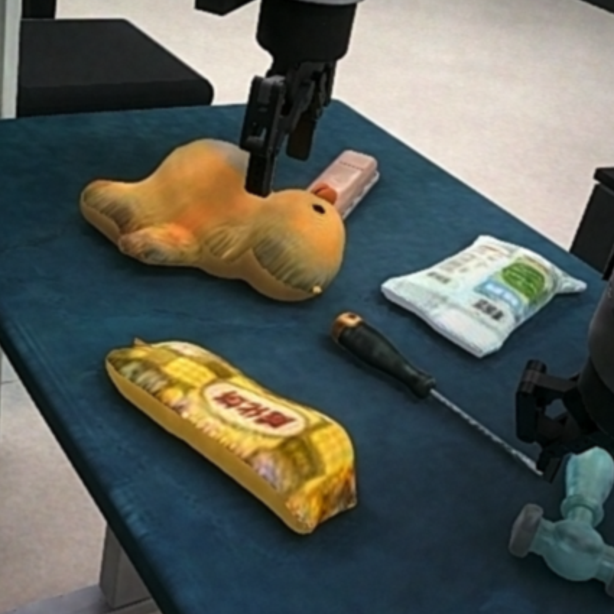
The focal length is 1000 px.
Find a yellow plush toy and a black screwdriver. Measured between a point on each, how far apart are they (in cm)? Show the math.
Yellow plush toy: pixel (182, 195), depth ~ 86.5 cm
Black screwdriver: pixel (373, 343), depth ~ 79.4 cm
Difference in the image plane ~ 19.8 cm
Depth difference = 86.5 - 79.4 = 7.1 cm
Distance = sqrt(difference in the image plane**2 + depth difference**2) = sqrt(19.8**2 + 7.1**2) = 21.0 cm
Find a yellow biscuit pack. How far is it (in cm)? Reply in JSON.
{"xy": [286, 439], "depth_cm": 64.7}
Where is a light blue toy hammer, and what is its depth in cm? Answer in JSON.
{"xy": [591, 476], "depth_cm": 68.3}
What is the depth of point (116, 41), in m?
2.15
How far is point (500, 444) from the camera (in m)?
0.74
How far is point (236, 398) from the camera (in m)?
0.69
